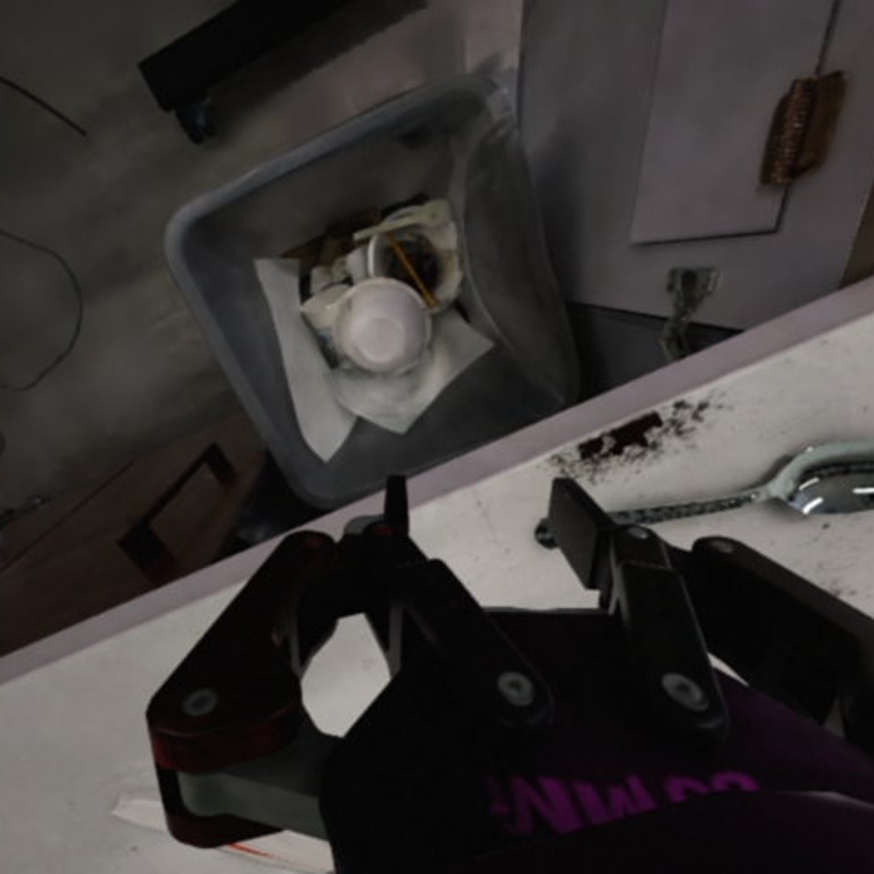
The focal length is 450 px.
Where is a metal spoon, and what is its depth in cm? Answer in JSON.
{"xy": [845, 487], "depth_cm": 24.0}
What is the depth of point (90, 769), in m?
0.317
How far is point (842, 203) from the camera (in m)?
0.250
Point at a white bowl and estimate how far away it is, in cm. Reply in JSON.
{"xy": [383, 326], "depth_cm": 64.4}
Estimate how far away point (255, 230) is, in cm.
59.2
